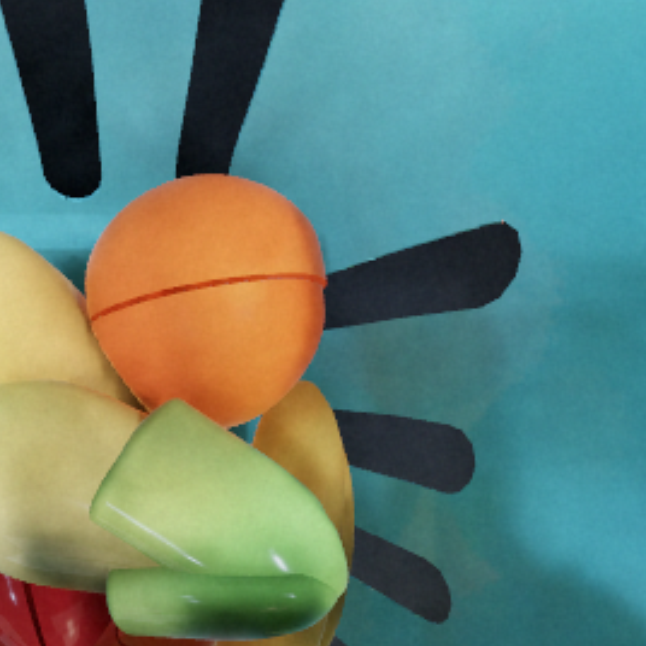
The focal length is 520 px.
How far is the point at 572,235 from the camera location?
0.09 meters

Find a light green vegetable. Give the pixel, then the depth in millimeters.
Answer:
(169, 531), 79 millimeters

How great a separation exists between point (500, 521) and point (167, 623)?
59 millimetres

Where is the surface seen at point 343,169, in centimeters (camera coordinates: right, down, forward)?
(0.0, -3.0, 13.1)

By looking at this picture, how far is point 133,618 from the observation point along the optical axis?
7.6 centimetres

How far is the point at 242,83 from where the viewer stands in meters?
0.17

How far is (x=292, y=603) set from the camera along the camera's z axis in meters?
0.08

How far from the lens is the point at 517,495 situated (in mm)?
92

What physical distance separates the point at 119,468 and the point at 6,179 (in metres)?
0.09

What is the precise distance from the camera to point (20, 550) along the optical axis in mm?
77

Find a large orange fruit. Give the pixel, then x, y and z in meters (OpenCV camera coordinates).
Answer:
[239, 372], at (-0.019, 0.012, 0.109)

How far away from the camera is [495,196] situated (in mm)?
103

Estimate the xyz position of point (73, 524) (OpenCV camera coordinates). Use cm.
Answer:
(-4.4, 3.5, 7.8)

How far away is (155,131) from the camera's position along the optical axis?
12.2cm
